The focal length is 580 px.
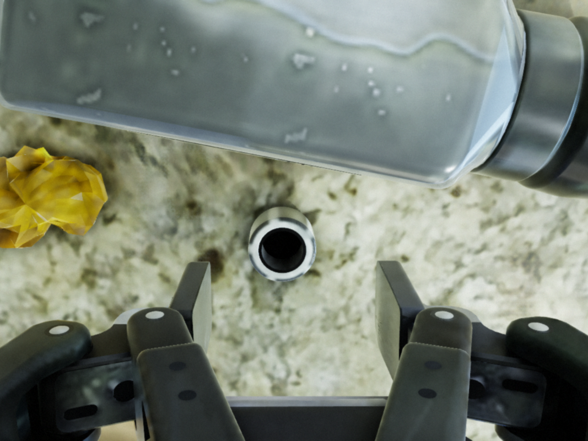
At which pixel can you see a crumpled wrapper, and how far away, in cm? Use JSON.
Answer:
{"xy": [80, 188], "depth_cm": 19.0}

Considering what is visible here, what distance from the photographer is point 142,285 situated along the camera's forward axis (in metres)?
0.21

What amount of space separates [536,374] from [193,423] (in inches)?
2.85

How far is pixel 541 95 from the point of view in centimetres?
14.9

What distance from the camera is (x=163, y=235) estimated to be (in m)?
0.21

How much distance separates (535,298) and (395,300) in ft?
0.35

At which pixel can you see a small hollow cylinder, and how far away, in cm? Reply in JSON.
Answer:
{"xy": [280, 245], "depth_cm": 20.7}

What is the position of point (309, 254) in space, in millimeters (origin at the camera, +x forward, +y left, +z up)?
(197, -5, -11)

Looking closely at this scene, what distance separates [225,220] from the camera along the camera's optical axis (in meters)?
0.21

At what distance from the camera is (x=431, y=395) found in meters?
0.09

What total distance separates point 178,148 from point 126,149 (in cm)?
1.8

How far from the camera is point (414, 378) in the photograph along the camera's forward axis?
3.72 inches

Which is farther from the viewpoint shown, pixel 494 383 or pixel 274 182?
pixel 274 182

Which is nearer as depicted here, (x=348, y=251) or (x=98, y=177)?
(x=98, y=177)

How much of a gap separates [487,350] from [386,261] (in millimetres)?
49

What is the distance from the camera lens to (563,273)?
219mm

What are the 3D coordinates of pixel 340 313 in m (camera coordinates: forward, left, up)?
(0.221, -0.018, -0.035)

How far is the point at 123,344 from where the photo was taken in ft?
0.40

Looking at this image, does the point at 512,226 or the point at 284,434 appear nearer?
the point at 284,434
